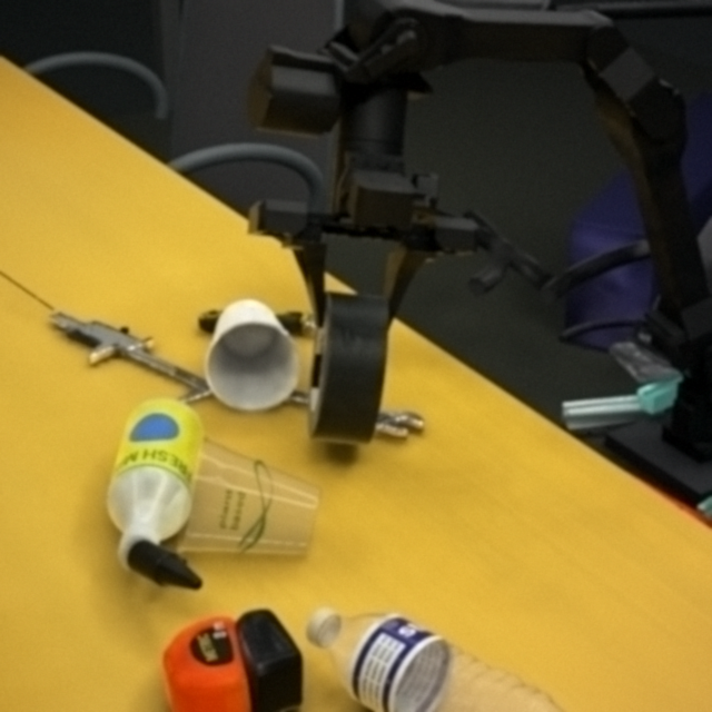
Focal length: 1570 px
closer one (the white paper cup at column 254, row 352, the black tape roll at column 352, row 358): the black tape roll
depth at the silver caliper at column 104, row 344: 1.51 m
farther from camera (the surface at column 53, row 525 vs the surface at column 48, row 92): the surface at column 48, row 92
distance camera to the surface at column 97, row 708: 1.05 m
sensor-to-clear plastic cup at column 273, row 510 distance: 1.17 m
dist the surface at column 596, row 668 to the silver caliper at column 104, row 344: 0.63 m
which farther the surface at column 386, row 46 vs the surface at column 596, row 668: the surface at column 386, row 46
